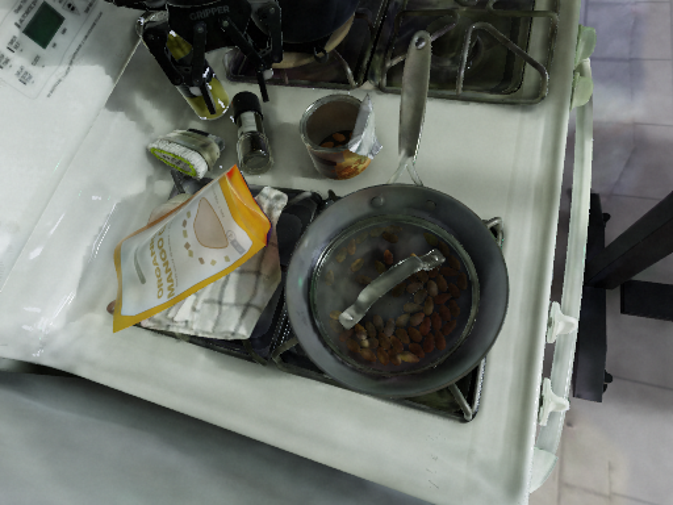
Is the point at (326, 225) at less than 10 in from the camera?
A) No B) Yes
A)
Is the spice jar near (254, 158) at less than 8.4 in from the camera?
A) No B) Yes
A)
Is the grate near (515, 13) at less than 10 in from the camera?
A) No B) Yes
A)
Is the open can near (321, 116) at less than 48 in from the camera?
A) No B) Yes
B)
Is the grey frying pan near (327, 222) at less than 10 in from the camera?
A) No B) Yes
A)
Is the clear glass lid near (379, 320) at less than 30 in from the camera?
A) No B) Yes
B)
